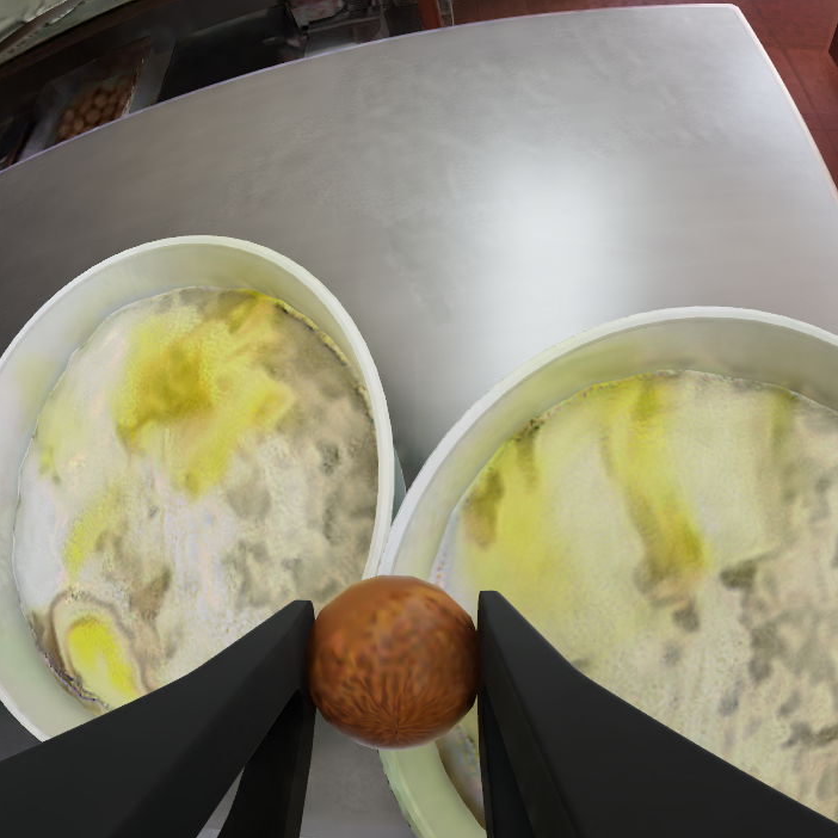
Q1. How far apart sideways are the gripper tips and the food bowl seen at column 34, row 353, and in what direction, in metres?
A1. left: 0.139 metres

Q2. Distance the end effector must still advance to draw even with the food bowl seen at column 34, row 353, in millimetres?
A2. about 112 millimetres

